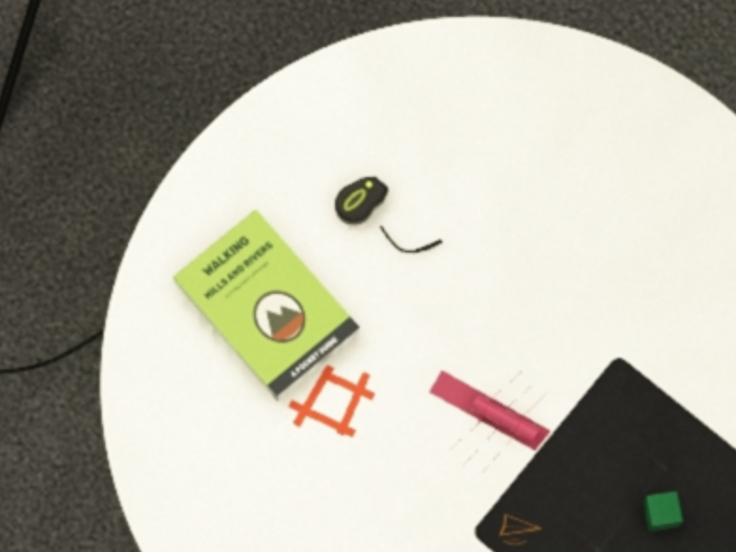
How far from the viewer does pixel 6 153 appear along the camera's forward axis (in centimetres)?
533.5

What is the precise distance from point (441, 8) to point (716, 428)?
1.313 meters

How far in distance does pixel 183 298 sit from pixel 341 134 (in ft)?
1.222

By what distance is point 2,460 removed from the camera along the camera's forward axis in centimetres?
518.4

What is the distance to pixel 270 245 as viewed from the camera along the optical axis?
445.2 cm

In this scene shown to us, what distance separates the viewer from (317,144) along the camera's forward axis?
14.884 ft

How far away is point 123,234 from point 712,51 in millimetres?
1183

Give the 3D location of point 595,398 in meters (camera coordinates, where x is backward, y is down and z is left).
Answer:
(-4.430, 0.193, -0.360)

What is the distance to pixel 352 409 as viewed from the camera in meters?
4.425

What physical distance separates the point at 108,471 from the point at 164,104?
72.1cm

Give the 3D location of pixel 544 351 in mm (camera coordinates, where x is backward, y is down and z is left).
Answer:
(-4451, 120, -281)

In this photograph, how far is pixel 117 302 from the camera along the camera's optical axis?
14.659ft

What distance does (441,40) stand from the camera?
4.583 m

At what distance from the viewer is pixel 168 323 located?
14.632 feet
